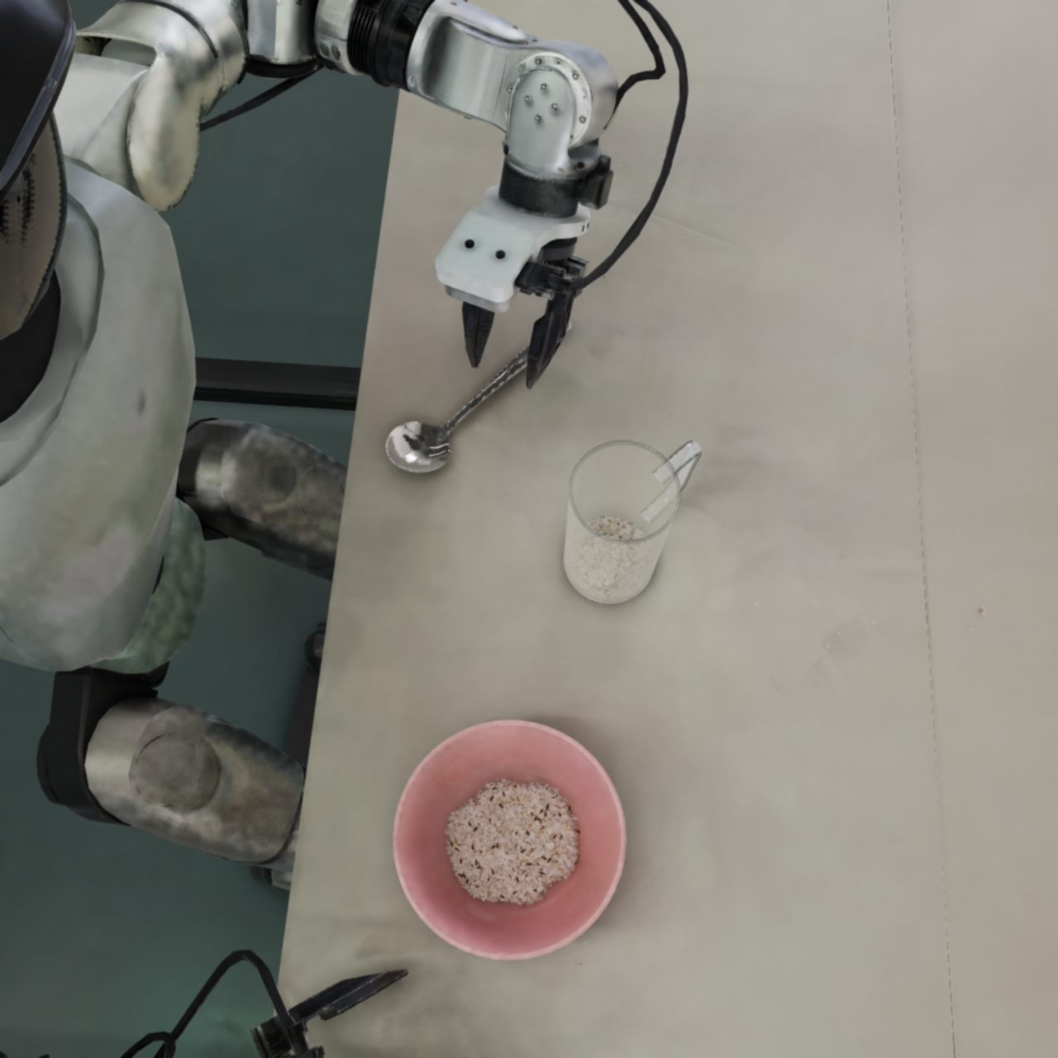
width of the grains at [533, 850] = 81 millimeters
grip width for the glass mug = 62 millimeters
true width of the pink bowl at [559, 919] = 134 millimeters
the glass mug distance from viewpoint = 710 millimeters
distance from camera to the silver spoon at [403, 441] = 808 millimeters
